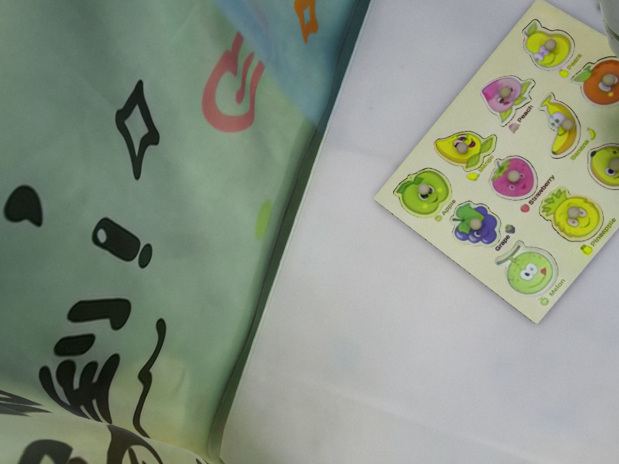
Question: Which is farther away in this picture, the point at (100, 124) or the point at (430, 71)?
Answer: the point at (430, 71)

Question: If I'm looking through this camera, how far away is the fruit puzzle board near (506, 268)?
Answer: 704 millimetres

Question: the depth at the point at (73, 111)?
Answer: 379 millimetres

Question: what is distance of the point at (543, 315) to the camera
Answer: 684 millimetres

Question: Tell which is farther away: the point at (264, 90) or the point at (114, 82).
Answer: the point at (264, 90)

Question: Checking: how far is the fruit puzzle board near (506, 268) from the point at (73, 111)?
Answer: 495 millimetres

